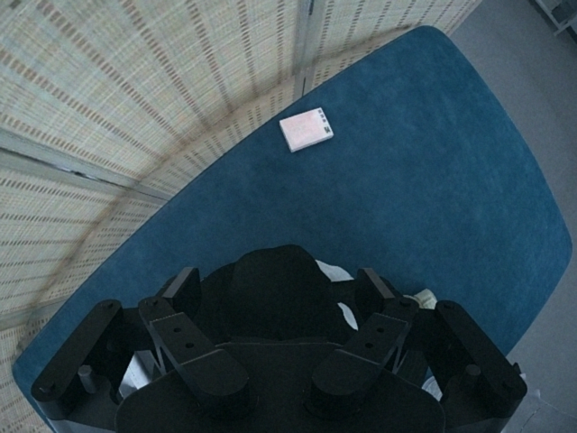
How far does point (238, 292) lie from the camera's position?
5.33 inches

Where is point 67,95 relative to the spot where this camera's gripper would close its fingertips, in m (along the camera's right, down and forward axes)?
(-0.287, -0.196, 0.113)

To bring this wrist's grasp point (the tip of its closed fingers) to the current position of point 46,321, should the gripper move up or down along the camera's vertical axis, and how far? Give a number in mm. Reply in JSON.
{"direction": "down", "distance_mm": 289}

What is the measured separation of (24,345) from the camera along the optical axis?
480mm

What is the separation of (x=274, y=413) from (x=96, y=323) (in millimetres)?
70

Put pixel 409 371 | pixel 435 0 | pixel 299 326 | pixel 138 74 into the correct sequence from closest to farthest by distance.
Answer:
pixel 299 326, pixel 409 371, pixel 138 74, pixel 435 0

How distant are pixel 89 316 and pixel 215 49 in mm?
420

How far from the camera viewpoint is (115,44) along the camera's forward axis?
0.825 feet

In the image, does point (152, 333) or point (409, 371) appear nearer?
point (152, 333)

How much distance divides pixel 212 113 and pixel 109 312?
55.5 centimetres

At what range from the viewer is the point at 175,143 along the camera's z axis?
0.598m

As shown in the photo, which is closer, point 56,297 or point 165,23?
point 165,23

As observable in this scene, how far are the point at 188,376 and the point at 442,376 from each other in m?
0.086

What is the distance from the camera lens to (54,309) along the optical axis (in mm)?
639

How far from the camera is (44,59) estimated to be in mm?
193

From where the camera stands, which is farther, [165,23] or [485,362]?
[165,23]

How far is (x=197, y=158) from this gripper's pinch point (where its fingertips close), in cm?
68.4

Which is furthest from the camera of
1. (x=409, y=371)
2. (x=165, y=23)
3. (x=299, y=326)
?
(x=165, y=23)

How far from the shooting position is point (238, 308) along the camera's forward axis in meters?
0.130

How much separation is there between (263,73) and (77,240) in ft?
2.011

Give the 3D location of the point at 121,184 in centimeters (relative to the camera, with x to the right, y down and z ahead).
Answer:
(-40.7, -7.8, 59.7)

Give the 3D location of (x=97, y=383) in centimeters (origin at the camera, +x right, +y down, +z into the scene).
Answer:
(-5.5, 4.8, 5.8)

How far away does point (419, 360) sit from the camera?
0.211 metres

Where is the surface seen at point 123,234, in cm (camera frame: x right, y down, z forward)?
(-54.0, 5.7, 80.4)

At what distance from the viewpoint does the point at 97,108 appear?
1.088ft

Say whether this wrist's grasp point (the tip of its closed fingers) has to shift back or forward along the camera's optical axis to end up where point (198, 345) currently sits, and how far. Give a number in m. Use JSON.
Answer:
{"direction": "back", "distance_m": 0.082}

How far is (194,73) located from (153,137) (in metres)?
0.179
